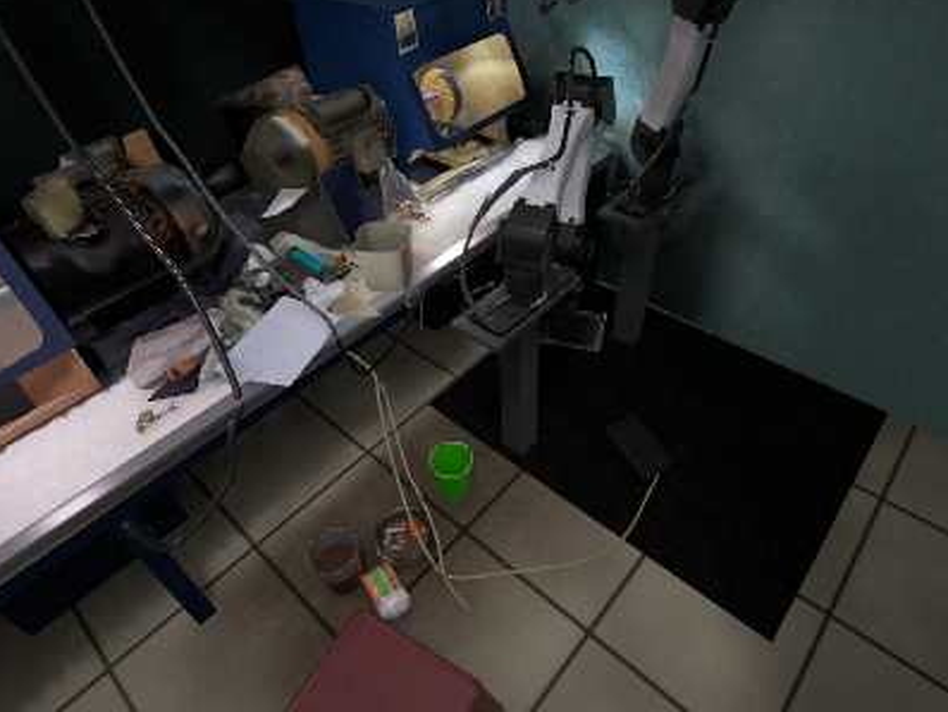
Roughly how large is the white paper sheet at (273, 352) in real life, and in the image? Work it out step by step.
Real span: about 15.4 cm
Edge pixels: (250, 379), (311, 310)
Apparent span = sqrt((311 - 250)^2 + (379 - 310)^2) = 92 px
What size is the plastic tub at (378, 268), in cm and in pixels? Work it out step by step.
Real span: about 12.4 cm
Edge pixels: (382, 222), (382, 290)
Apparent span = 290 - 222 = 68 px
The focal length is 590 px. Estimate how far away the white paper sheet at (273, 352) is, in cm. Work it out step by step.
Distance from the camera = focal length * real span / apparent span = 590 * 15.4 / 92 = 98.8 cm
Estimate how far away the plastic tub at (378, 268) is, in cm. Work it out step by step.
Distance from the camera = focal length * real span / apparent span = 590 * 12.4 / 68 = 107.6 cm
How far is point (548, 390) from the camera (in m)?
1.371
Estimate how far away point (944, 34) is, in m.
0.888
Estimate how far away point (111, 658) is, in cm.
99.5
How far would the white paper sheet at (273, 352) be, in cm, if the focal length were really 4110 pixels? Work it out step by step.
Distance from the camera = focal length * real span / apparent span = 4110 * 15.4 / 92 = 688.0 cm
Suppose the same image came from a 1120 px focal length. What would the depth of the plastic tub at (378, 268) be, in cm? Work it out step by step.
Distance from the camera = focal length * real span / apparent span = 1120 * 12.4 / 68 = 204.2 cm
